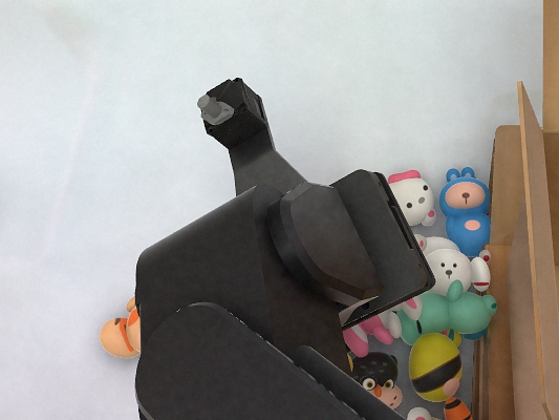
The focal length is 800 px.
Input: How far does the camera sit from the point at (446,197), in inches?
Output: The depth is 20.5 inches.
Input: Distance of the dinosaur figurine at (432,317) from the lens, in inches?
Output: I'd say 18.6 inches.
Input: Give me the direct distance from the bee figurine at (425,363) to the blue bear figurine at (466,221). Answer in inches.
Output: Estimated: 4.1 inches.
Input: The flattened cardboard boxes at (484,398) and the dinosaur figurine at (432,317): distance, in inches?
Output: roughly 2.2 inches
Input: Can you tell if the point at (171,301) is more than 7 inches away from the camera?
Output: Yes.
